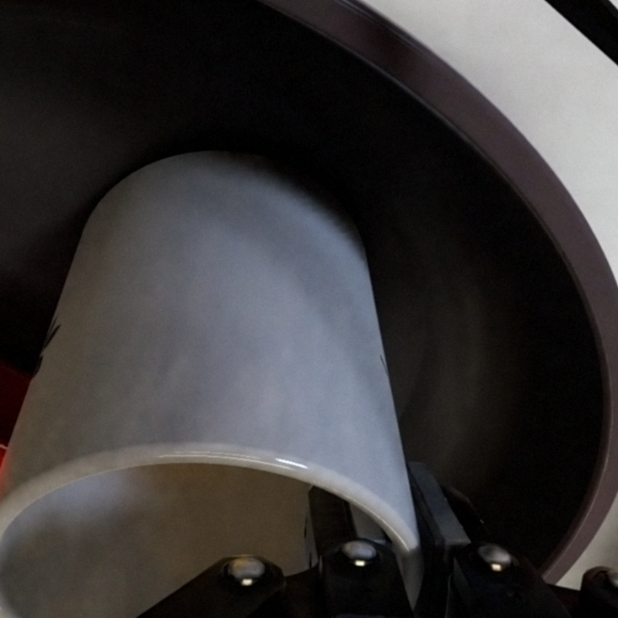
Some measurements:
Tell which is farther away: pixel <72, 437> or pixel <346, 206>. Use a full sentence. Of the pair pixel <72, 437> and pixel <346, 206>, the one farther out is pixel <346, 206>.
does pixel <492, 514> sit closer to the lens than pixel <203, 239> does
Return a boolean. False
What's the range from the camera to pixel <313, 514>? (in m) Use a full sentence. Seen from the camera, pixel <313, 514> lies at a depth of 0.144 metres.
